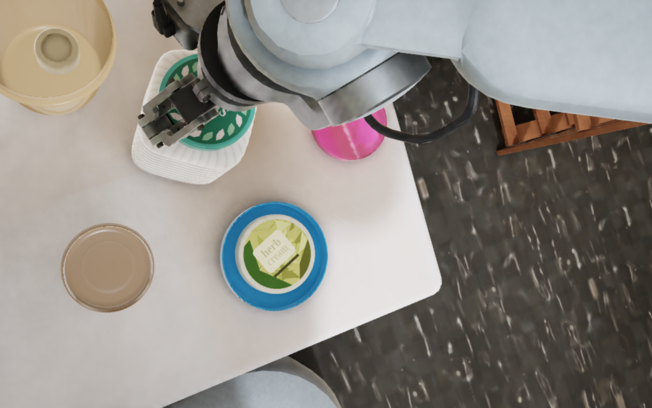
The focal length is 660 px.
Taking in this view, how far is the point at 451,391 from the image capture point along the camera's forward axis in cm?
139.6

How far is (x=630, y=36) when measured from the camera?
26.7 centimetres

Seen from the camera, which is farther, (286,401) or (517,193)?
(517,193)

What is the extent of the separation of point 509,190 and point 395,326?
0.40 meters

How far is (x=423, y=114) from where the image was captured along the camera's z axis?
140.8 cm

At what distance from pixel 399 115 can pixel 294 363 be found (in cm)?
58.4

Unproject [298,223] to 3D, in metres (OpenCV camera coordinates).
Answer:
(-0.034, 0.024, 0.807)

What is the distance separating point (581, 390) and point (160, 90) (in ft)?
4.19

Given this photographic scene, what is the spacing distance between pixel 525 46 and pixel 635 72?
1.78 inches

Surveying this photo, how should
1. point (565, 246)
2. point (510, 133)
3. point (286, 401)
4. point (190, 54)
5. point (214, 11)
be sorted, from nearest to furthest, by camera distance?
point (214, 11) < point (190, 54) < point (286, 401) < point (510, 133) < point (565, 246)

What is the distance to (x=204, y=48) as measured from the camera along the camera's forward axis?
41.2 cm

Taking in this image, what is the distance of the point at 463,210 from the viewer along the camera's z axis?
142.7 cm

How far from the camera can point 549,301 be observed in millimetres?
1485

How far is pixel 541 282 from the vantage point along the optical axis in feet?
4.86

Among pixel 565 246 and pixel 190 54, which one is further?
pixel 565 246

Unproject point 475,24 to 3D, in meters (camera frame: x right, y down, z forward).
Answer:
(0.062, -0.074, 0.275)

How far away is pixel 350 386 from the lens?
52.13 inches
